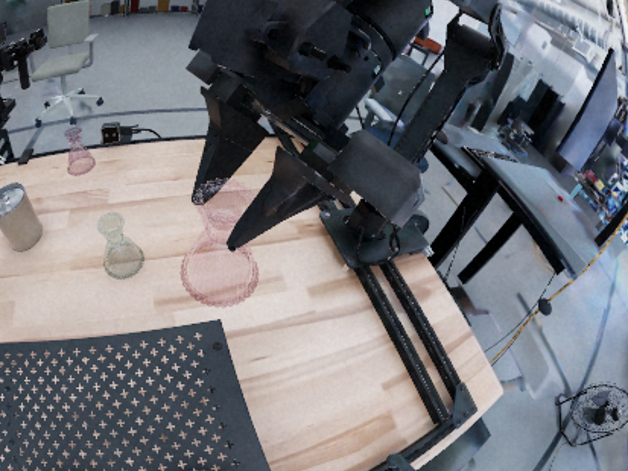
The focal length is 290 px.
What's the straight distance from the black metal rack at (250, 459) over to the metal can at (29, 233), in mm? Leave out the unit. Answer: 467
What's the length of the vector from the spot at pixel (248, 328) to the pink glass candlestick holder at (236, 280), in mm? Leave out the unit. Answer: 196
Need the camera-distance difference: the metal can at (29, 233) minus the black metal rack at (250, 459). (Unit: mm) Leave out the unit. Answer: 134
Does the pink glass candlestick holder at (236, 280) appear closer to the camera than the spot at pixel (248, 328) in this picture? True or false? Answer: True
